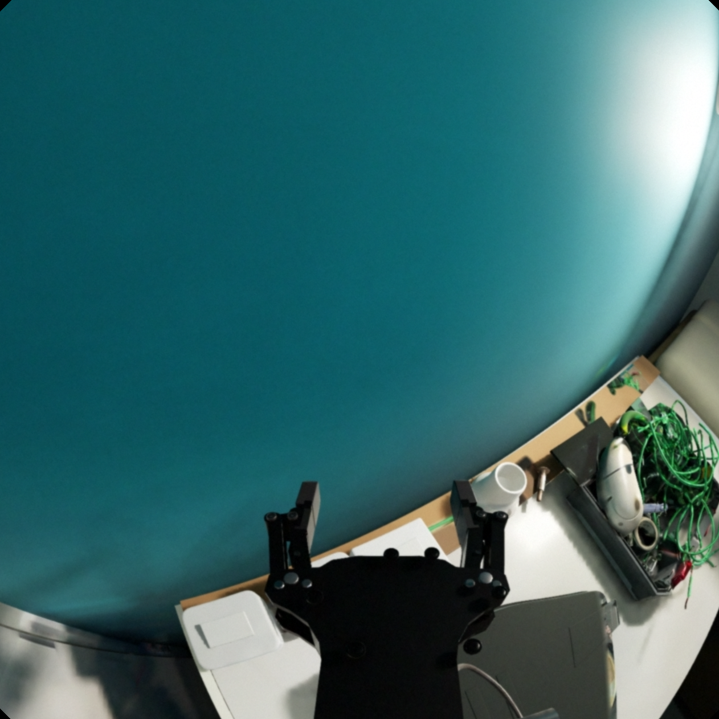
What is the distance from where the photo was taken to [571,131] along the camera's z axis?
0.14m

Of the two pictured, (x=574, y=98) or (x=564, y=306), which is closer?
(x=574, y=98)

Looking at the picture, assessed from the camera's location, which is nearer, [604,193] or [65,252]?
[65,252]

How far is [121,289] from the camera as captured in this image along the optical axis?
9.8cm

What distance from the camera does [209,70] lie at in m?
0.07

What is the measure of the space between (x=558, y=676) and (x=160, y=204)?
0.42 meters

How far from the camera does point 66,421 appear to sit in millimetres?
114

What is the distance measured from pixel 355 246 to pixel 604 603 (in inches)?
15.57

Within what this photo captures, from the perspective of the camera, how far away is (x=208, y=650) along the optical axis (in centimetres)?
18.6

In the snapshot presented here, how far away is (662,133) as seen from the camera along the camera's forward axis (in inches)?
7.28

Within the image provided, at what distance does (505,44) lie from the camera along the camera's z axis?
94 mm

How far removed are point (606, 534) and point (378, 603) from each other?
0.38m

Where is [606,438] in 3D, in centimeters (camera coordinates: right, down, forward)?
(34.3, 11.0, 38.6)

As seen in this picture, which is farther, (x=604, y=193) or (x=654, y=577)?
(x=654, y=577)

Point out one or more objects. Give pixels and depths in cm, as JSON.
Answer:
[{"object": "beige ring", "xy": [652, 536], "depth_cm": 29.5}]

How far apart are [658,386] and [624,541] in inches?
18.50

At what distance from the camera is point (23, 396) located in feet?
0.31

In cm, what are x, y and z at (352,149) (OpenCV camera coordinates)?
(-0.3, -7.5, 10.7)
